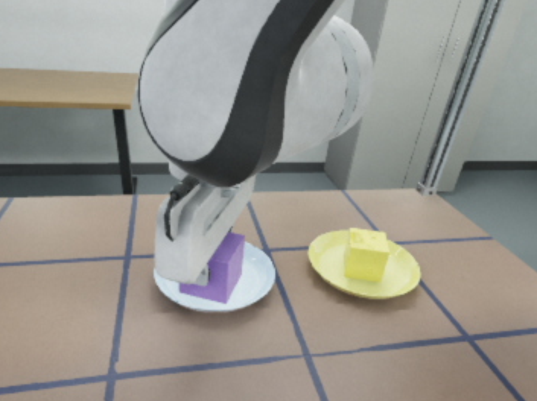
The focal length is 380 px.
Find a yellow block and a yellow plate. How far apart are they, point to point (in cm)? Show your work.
Yellow block: at (364, 254), depth ≈ 59.9 cm
Yellow plate: at (329, 266), depth ≈ 65.3 cm
Offset in the image plane ≈ 5.0 cm
Depth offset = 65.3 − 59.9 = 5.4 cm
Total distance = √(offset in the image plane² + depth offset²) = √(5.0² + 5.4²) = 7.4 cm
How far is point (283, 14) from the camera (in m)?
0.17
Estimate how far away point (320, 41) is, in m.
0.23
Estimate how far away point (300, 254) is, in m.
0.68
